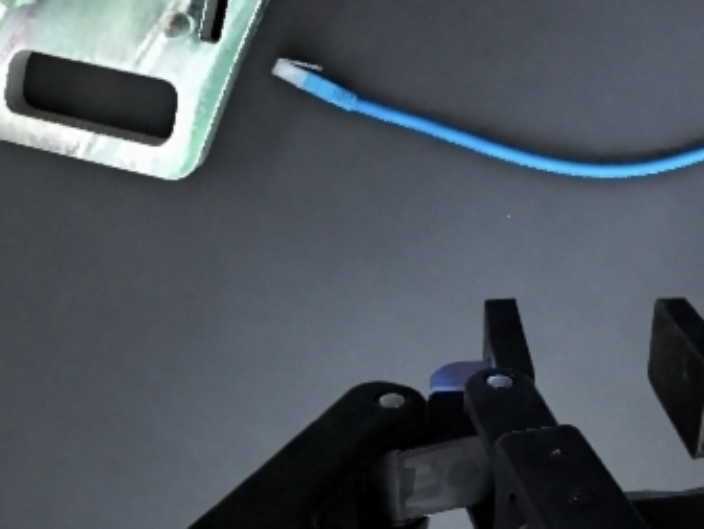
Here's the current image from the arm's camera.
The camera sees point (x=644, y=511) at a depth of 0.090 metres.
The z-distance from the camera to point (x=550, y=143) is 0.348 metres.
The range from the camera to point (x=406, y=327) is 0.379 metres.
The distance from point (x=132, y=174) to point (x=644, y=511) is 0.313 metres.
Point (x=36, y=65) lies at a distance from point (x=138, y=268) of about 0.113 metres.
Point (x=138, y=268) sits 0.372 metres from the camera.
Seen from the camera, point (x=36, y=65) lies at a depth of 0.341 metres.
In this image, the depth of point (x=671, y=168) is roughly 0.342 metres.
